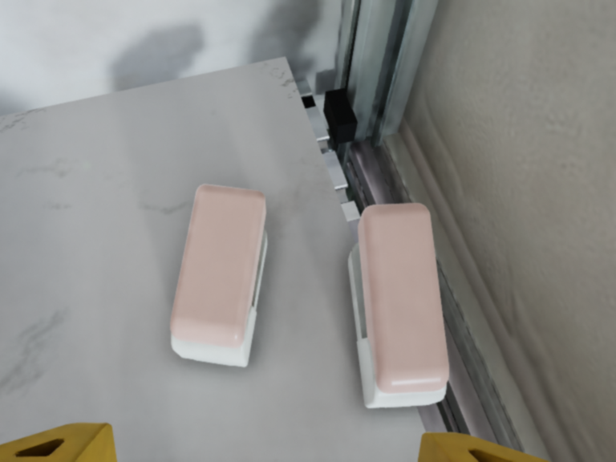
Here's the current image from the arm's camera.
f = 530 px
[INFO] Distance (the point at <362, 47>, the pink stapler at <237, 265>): 123 millimetres
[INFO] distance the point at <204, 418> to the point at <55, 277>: 86 millimetres
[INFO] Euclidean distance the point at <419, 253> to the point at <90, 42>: 170 millimetres
